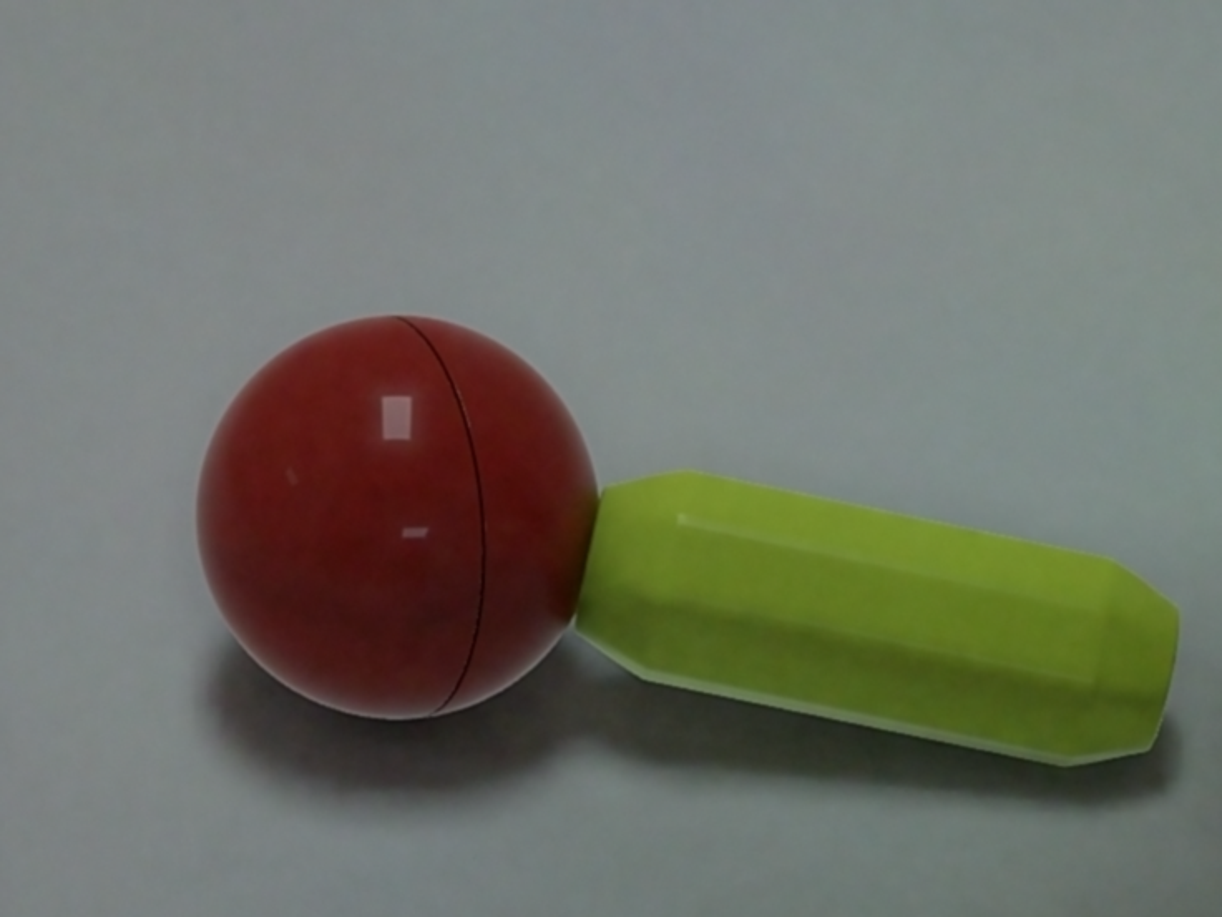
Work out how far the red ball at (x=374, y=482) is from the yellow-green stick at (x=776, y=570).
About 1.4 inches
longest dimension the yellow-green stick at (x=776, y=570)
About 2.0 inches
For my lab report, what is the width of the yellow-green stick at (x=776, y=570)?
About 0.7 inches
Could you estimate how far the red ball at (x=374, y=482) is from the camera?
About 17.3 inches
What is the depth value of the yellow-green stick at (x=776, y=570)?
About 17.7 inches
